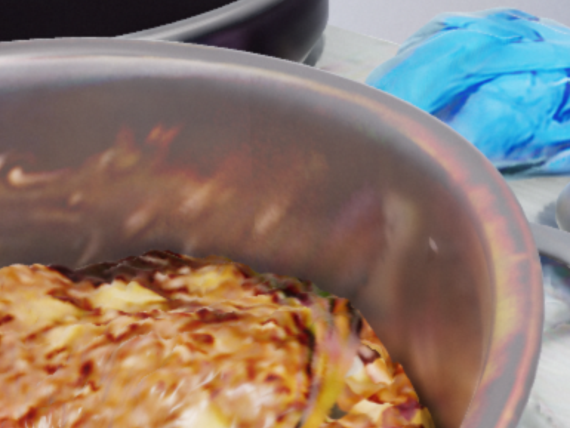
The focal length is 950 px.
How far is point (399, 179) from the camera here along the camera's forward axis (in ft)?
0.767

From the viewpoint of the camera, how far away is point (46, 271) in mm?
301

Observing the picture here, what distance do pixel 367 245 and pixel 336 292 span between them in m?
0.027

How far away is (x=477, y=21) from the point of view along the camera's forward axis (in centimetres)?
47.6

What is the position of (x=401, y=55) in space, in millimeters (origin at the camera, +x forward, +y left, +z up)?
(464, -57, 76)

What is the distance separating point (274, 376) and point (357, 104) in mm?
73

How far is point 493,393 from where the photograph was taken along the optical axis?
0.142 metres

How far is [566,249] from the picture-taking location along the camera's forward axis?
7.97 inches

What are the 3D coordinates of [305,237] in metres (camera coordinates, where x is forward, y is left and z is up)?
(0.278, -0.006, -0.007)

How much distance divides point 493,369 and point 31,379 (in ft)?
0.479

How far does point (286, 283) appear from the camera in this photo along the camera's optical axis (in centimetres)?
28.4

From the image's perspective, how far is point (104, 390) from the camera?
246 mm

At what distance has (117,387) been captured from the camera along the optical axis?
244mm

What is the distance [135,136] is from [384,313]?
3.69 inches

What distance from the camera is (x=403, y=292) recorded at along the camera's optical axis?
245 mm

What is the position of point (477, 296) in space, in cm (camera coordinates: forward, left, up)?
(18.9, -3.9, -1.7)

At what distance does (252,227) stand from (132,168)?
41mm

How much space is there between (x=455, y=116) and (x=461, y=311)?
256 mm
